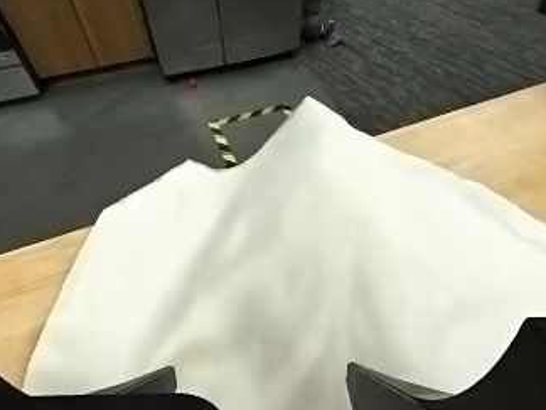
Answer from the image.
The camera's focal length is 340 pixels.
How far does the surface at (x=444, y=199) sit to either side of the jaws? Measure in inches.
right 4.4 inches
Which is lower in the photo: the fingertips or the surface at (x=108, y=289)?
the fingertips
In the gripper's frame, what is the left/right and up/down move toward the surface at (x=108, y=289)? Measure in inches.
left 4.0 inches, down 0.7 inches
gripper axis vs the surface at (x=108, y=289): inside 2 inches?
no
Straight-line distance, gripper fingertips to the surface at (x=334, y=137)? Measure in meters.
about 0.142 meters
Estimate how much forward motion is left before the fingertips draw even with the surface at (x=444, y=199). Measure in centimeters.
about 8.2 centimeters
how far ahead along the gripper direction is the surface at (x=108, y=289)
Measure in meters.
about 0.076 meters
